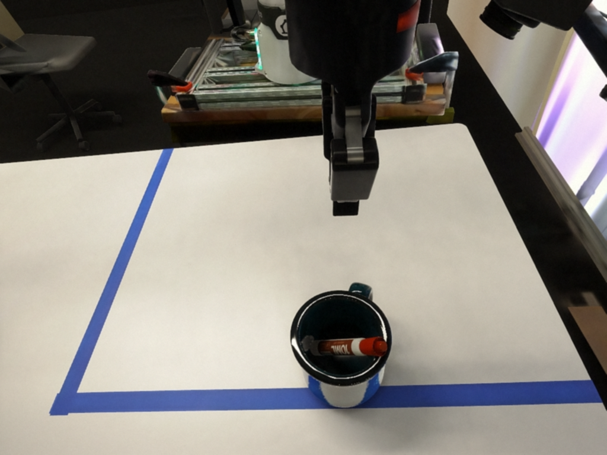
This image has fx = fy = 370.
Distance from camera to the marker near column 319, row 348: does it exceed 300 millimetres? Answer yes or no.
Yes.
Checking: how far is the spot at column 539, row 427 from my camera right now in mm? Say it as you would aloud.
Three hundred eighty-six millimetres.
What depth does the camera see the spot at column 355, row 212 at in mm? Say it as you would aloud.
Three hundred nine millimetres.
